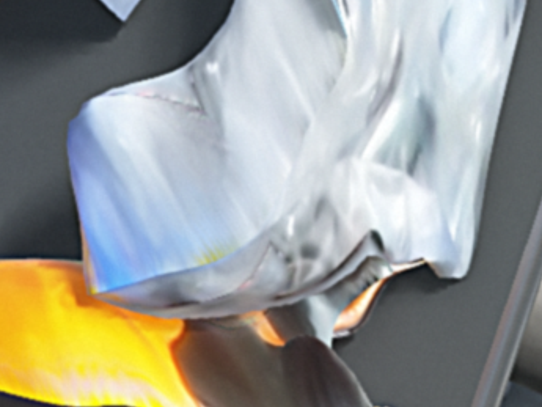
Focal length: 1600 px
the orange packet at (25,313) depth from viewpoint: 14.6 inches
pixel (330,373)/pixel (456,341) farther from lens: pixel (456,341)
the orange packet at (25,313) / the white bag at (355,85) distance: 3.8 inches
viewer distance to pixel (417,404): 15.8 inches
measured depth of pixel (220,340): 14.6 inches
pixel (255,373) vs pixel (209,35) farther: pixel (209,35)
distance camera to the white bag at (355,85): 15.5 inches
